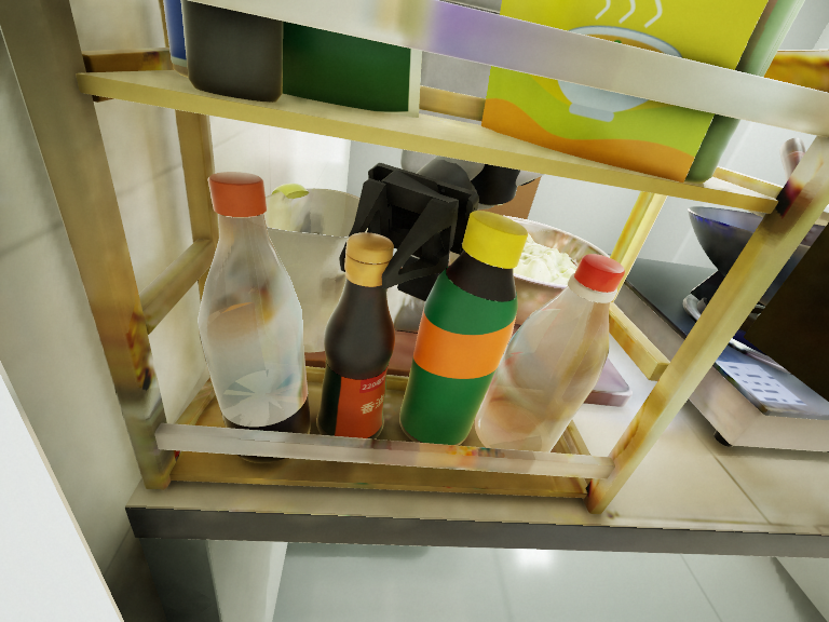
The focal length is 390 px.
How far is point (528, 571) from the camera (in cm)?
107.9
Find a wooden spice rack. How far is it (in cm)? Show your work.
Location: (94, 229)
Edge pixels: (65, 232), (779, 271)
Size in the image = √((779 - 65)² + (271 - 232)²) = 715 px
True size ≈ 40.4 cm
Distance from the camera = focal length × true size / size in the image = 390 × 40.4 / 715 = 22.0 cm
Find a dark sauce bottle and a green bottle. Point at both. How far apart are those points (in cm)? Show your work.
Dark sauce bottle: pixel (367, 334), depth ≈ 31.3 cm
Green bottle: pixel (470, 293), depth ≈ 29.8 cm
Gap in the image plane ≈ 8.6 cm
Depth gap = 31.3 - 29.8 = 1.5 cm
Distance = √(gap in the image plane² + depth gap²) = √(8.6² + 1.5²) = 8.7 cm
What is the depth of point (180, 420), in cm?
35.9
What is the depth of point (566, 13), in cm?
21.2
